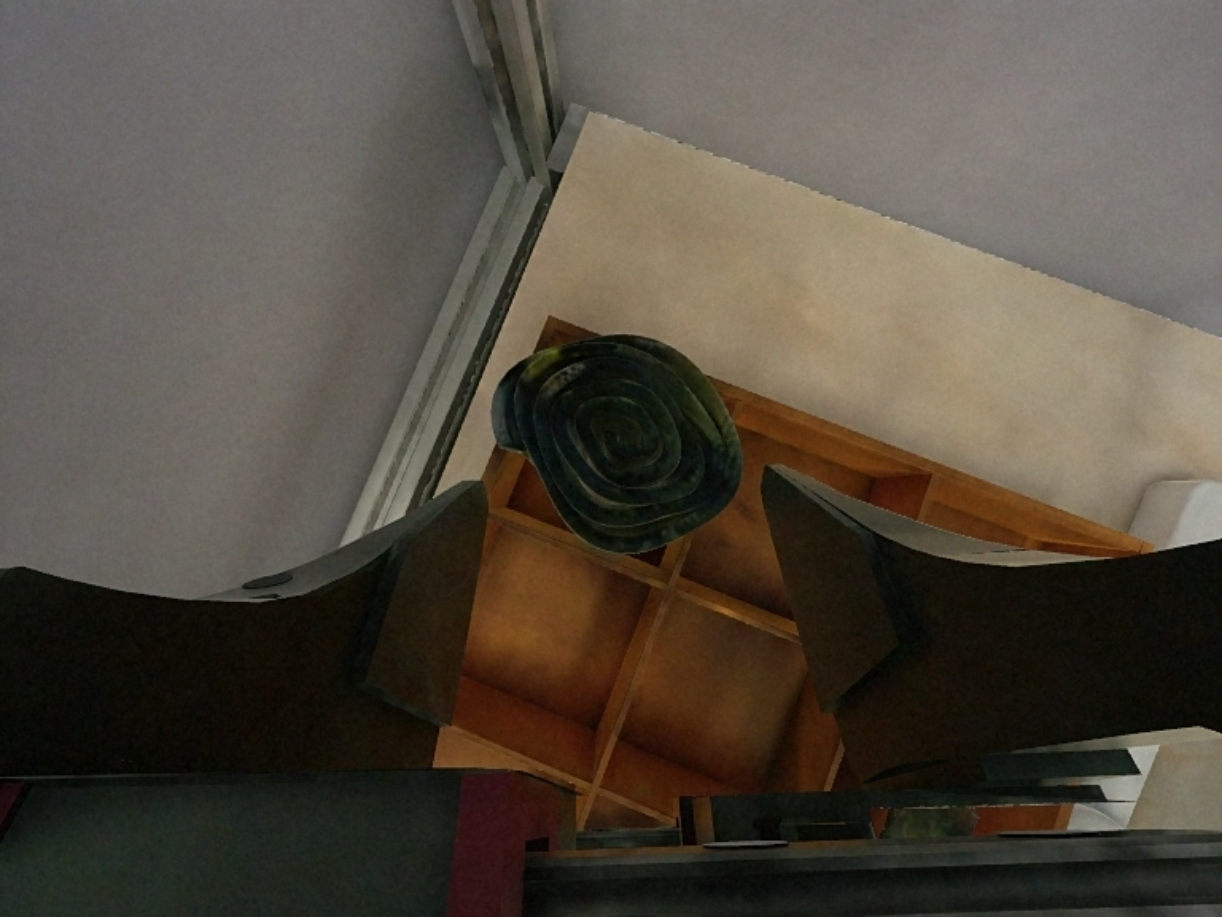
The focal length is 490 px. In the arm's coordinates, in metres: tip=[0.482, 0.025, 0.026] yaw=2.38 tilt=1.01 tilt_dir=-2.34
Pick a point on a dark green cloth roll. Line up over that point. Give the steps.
Dark green cloth roll: at (567, 401)
Where the gripper would land: (620, 468)
Error right in the picture ≈ -0.018 m
Error up in the picture ≈ 0.024 m
Picture right, in the arm's axes = (cos(yaw), sin(yaw)) = (cos(2.38), sin(2.38)) = (-0.724, 0.690)
Picture up, in the arm's axes = (-sin(yaw), cos(yaw)) = (-0.690, -0.724)
Move = error right × picture right + error up × picture up = -0.018 × (-0.724, 0.690) + 0.024 × (-0.690, -0.724) = (-0.004, -0.030) m
Target = tip + move = (0.482, 0.025) + (-0.004, -0.030) = (0.478, -0.005) m
Distance to move = √((-0.004)² + (-0.030)²) = 0.030 m
Lined up already (within 0.02 m)? 0.030 ≥ 0.02, so no
